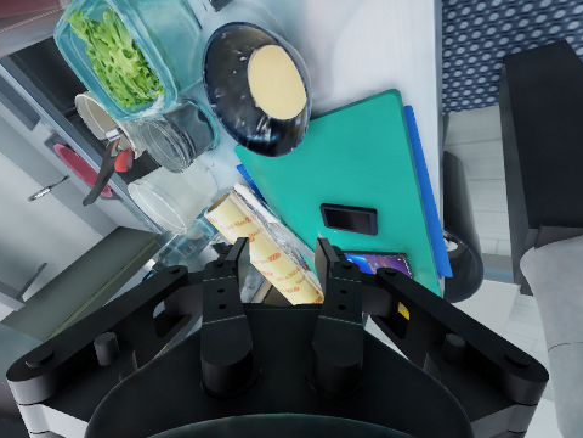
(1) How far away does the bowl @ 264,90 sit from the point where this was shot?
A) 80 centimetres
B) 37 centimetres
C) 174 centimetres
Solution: B) 37 centimetres
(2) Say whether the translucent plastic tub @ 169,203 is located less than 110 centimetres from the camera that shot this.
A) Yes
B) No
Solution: A) Yes
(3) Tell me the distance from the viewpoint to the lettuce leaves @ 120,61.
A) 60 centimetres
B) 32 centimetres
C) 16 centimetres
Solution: B) 32 centimetres
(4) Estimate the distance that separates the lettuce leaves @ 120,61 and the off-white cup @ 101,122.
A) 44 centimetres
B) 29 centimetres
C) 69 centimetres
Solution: B) 29 centimetres
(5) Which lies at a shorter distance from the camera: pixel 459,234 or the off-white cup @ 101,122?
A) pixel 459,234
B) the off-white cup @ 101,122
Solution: B) the off-white cup @ 101,122
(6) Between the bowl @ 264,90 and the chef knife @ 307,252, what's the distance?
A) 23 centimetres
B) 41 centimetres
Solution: B) 41 centimetres
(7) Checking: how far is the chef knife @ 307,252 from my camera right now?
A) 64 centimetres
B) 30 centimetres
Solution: A) 64 centimetres
